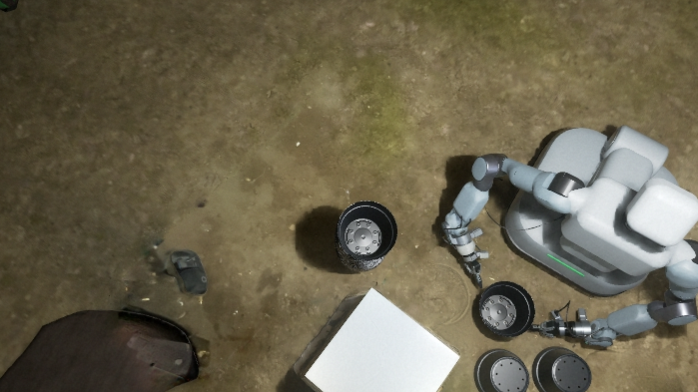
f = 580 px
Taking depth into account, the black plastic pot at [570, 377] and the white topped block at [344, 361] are 3.0 ft apart.
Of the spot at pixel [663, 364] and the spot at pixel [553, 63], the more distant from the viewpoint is the spot at pixel [553, 63].
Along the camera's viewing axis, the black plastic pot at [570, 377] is 7.6 ft out.
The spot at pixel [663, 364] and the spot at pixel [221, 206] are 6.6 ft apart.
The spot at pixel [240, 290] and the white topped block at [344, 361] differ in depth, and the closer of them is the white topped block at [344, 361].
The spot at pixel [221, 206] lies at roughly 8.9 ft from the camera.
